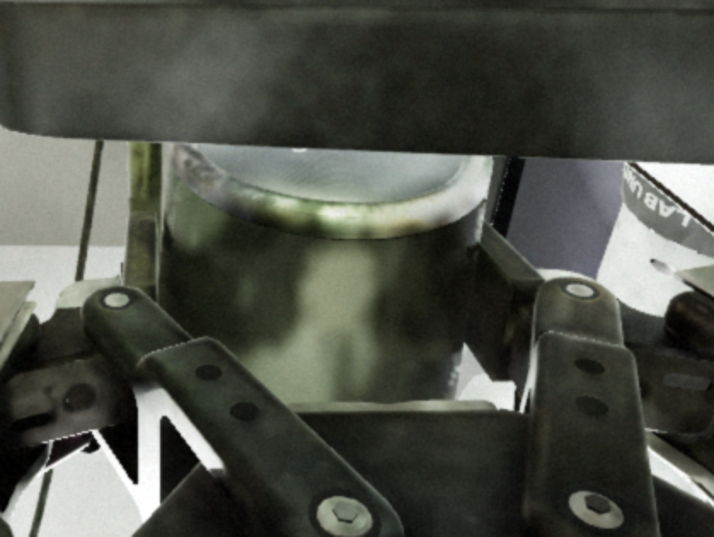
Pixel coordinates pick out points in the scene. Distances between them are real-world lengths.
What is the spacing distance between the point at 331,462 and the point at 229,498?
0.042 ft

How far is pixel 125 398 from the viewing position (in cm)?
11.9

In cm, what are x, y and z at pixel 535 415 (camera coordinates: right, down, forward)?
(2.0, 1.7, 9.9)

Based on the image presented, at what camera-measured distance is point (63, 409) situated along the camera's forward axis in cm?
11.3

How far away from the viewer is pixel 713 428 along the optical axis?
5.54 inches

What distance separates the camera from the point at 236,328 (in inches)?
5.06

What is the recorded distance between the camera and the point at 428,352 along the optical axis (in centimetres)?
13.9

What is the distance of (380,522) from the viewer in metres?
0.078

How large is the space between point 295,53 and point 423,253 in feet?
0.159

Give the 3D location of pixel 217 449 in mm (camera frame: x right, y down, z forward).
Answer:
(-17, 21, 85)

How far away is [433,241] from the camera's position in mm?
124

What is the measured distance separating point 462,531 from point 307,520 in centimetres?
2.0

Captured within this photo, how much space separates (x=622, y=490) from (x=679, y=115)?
0.041m

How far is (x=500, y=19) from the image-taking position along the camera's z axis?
8.4 cm

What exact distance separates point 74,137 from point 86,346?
3.9cm

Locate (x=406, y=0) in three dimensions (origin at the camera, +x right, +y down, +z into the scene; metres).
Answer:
(0.005, -0.030, 0.085)

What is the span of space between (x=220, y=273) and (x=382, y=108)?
0.048 metres

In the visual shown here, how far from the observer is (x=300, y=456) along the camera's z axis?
8.4 centimetres
